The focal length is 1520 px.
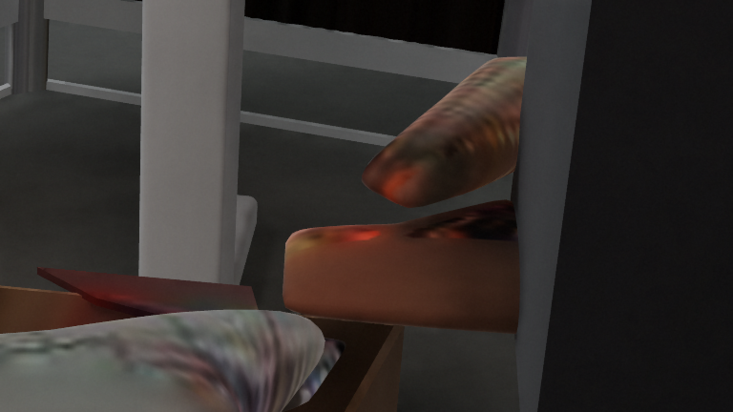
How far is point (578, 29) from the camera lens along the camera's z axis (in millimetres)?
295

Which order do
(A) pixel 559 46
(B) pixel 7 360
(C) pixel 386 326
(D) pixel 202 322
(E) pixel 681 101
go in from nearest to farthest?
(E) pixel 681 101, (A) pixel 559 46, (B) pixel 7 360, (D) pixel 202 322, (C) pixel 386 326

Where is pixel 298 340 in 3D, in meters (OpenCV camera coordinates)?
(-0.021, 0.042, 0.471)

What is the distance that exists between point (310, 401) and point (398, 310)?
7.03 inches

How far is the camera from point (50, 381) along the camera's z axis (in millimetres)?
403

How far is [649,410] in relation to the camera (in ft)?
1.01

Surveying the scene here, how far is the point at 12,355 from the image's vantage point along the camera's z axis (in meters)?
0.41

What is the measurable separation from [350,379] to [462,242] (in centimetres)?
15.8

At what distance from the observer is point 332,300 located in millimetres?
376

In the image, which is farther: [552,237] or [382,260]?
[382,260]

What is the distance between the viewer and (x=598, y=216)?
11.53 inches

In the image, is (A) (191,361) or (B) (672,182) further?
(A) (191,361)

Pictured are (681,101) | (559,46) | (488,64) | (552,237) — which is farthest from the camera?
(488,64)

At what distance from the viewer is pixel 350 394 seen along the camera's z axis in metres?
0.54

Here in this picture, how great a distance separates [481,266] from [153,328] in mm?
102

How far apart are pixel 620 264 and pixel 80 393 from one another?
0.17 m

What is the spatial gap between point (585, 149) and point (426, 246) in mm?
111

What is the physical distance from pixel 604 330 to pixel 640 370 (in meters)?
0.01

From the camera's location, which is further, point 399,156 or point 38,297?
point 38,297

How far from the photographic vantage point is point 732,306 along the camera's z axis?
0.979ft

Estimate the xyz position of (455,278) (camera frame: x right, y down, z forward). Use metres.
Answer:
(0.022, 0.018, 0.382)

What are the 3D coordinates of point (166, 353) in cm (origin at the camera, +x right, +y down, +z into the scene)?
(-5.5, 4.1, 42.1)

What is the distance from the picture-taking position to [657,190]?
29.0 centimetres
